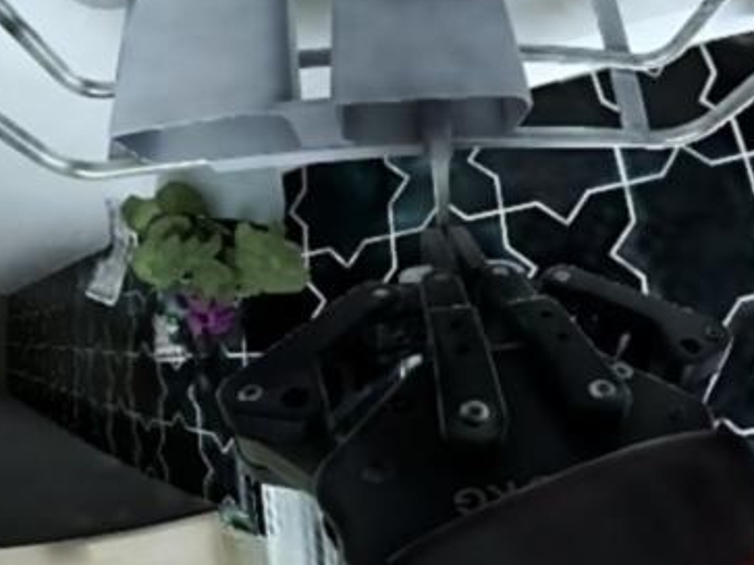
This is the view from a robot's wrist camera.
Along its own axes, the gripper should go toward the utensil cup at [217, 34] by three inches left and three inches up.
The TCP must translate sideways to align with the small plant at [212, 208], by six inches left.
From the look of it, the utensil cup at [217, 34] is six inches from the camera.
